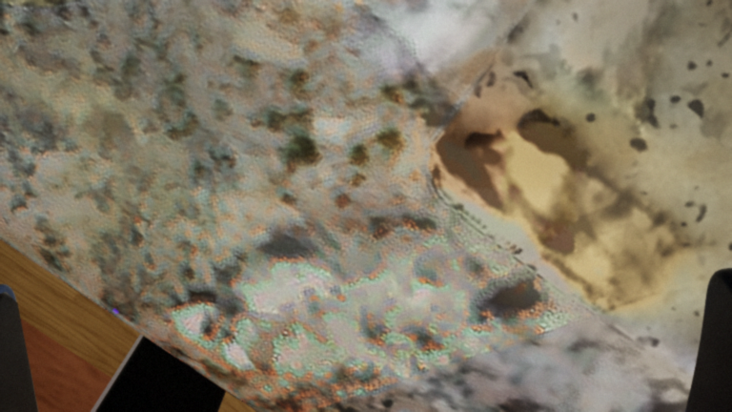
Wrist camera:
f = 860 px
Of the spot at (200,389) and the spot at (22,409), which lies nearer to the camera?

Looks like the spot at (22,409).

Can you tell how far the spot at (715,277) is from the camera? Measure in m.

Around 0.076 metres.

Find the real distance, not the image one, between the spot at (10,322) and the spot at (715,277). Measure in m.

It's about 0.062 metres.

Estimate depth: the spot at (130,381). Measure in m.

0.715 metres.

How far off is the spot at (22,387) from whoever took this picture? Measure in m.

0.080 metres, roughly.

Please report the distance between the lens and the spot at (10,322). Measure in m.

Close to 0.077 metres.

